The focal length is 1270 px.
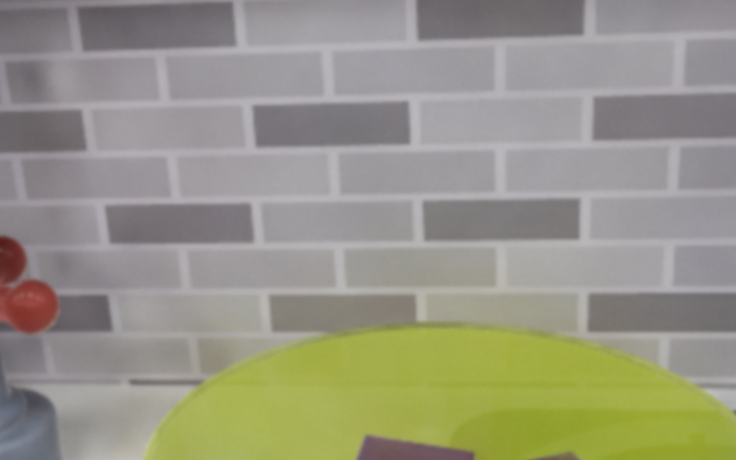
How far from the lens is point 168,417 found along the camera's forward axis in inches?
9.99

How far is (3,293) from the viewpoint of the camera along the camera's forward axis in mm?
299

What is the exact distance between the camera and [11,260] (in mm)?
324

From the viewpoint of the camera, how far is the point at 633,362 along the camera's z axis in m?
0.278
